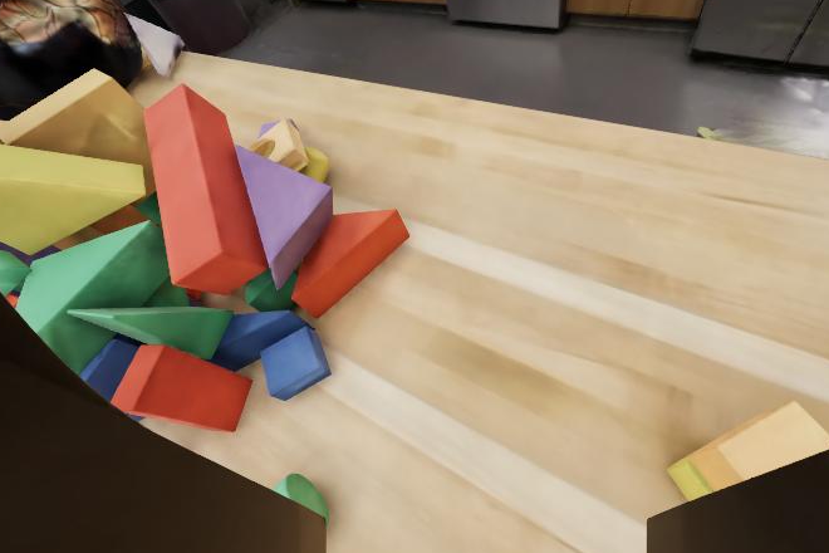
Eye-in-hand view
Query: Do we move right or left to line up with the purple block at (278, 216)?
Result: Going by the photo, left.
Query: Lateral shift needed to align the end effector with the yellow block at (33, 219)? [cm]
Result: 25.8 centimeters to the left.
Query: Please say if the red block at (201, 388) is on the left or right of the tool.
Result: I'd say left.
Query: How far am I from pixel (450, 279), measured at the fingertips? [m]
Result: approx 0.218 meters
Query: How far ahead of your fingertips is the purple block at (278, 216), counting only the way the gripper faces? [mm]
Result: Roughly 163 millimeters ahead of the tips.
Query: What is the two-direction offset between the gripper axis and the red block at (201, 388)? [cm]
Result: Move 17.5 centimeters to the left and 1.6 centimeters down.
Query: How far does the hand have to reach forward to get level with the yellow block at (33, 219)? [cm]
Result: 13.0 centimeters or so.
